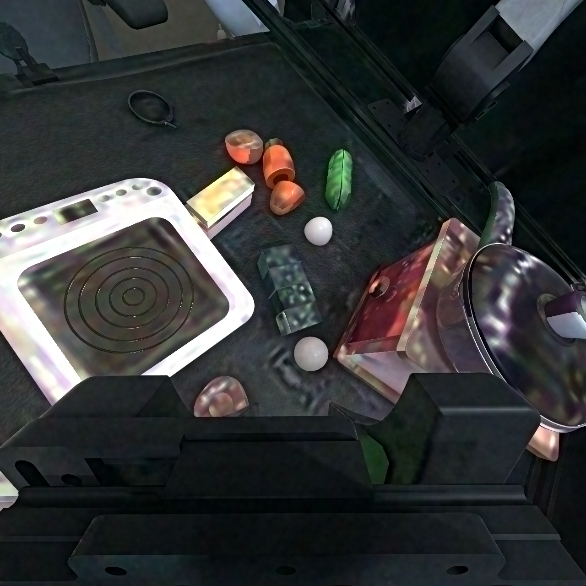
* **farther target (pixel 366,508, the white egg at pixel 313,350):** the white egg at pixel 313,350
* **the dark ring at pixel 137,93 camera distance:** 0.27 meters
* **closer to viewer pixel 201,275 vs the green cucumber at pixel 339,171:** pixel 201,275
